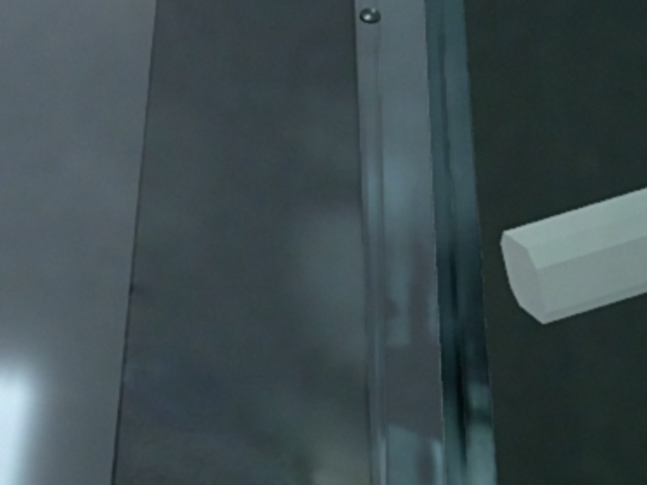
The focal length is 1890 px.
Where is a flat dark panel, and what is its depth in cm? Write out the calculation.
Location: (263, 394)
Endpoints: (122, 344), (368, 364)
Apparent size = √((368 − 122)² + (364 − 344)²) = 247 px
True size ≈ 9.3 cm
Distance from the camera = focal length × true size / apparent size = 1890 × 9.3 / 247 = 71.2 cm
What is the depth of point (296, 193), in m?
0.779
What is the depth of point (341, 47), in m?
0.848
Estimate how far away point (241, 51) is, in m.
0.845
